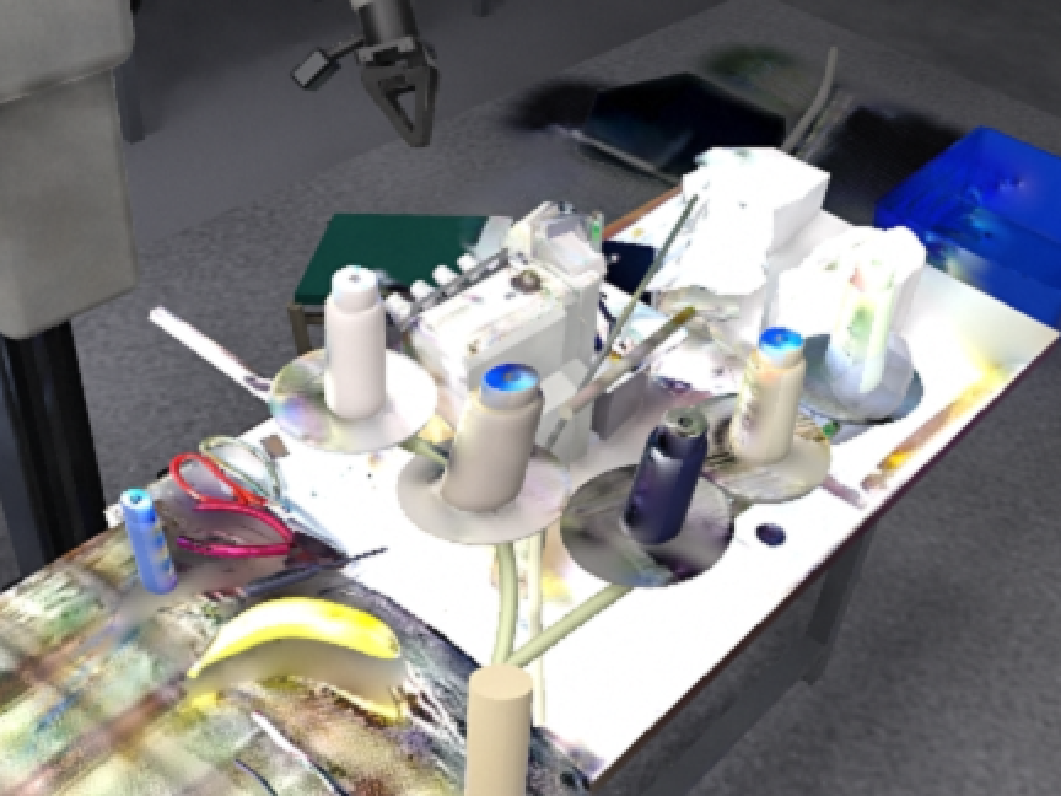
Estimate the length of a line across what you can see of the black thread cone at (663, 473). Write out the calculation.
Physical size ≈ 4.7 cm
Edge pixels: (639, 466), (697, 485)
Size in the image = √((697 - 639)² + (485 - 466)²) = 61 px
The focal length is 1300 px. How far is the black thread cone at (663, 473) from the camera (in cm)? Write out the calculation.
Depth = focal length · physical size / size in the image = 1300 · 4.7 / 61 = 100.2 cm
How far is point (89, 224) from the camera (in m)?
1.362
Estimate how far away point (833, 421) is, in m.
1.194
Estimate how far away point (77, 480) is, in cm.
171.7
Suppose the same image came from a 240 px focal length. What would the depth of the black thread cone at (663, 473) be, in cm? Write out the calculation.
Depth = focal length · physical size / size in the image = 240 · 4.7 / 61 = 18.5 cm
